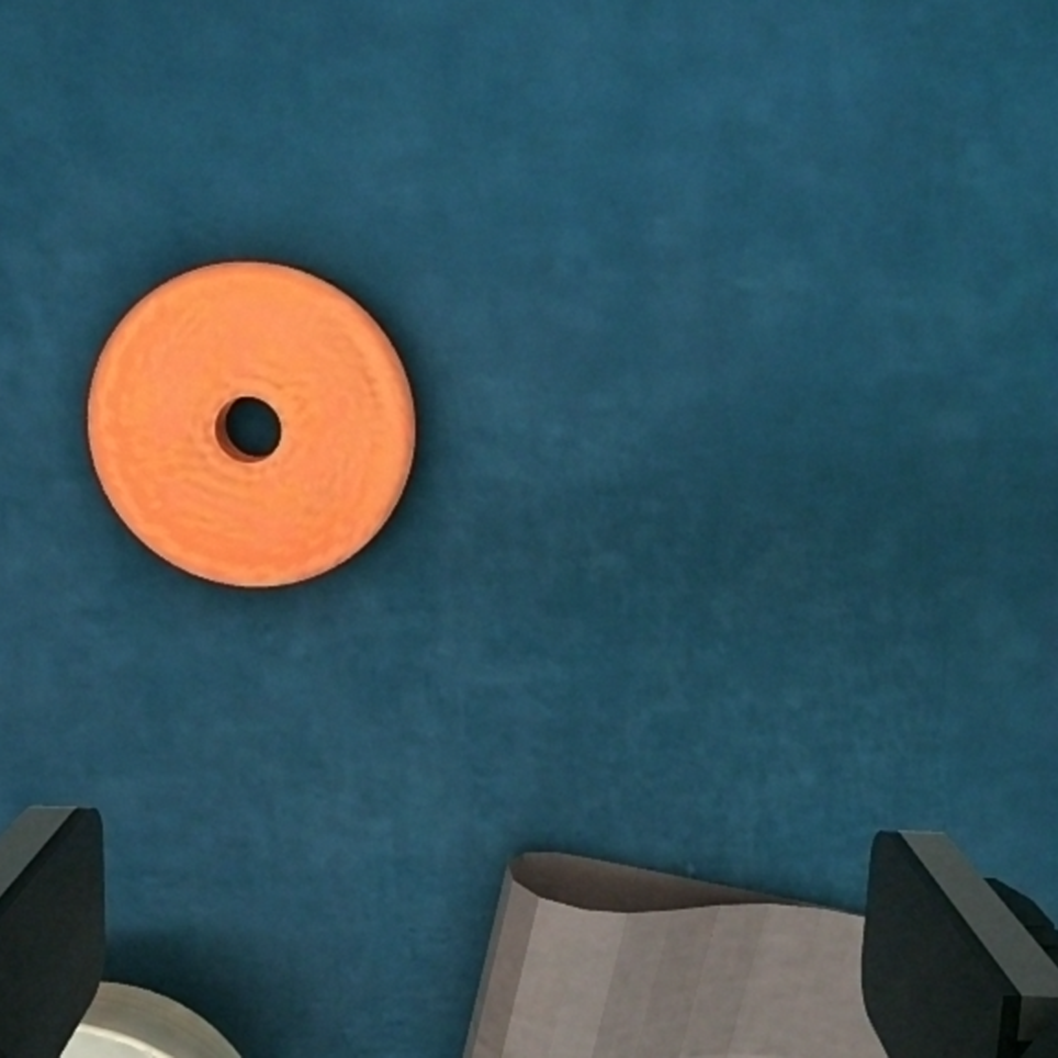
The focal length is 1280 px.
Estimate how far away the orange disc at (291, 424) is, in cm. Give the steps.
Actual size ~ 8.6 cm
Edges: (88, 424), (414, 424)
Size in the image = 414 - 88 = 326 px
Depth = focal length * actual size / size in the image = 1280 * 8.6 / 326 = 33.8 cm
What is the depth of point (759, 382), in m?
0.347
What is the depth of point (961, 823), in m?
0.371
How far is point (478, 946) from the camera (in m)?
0.379
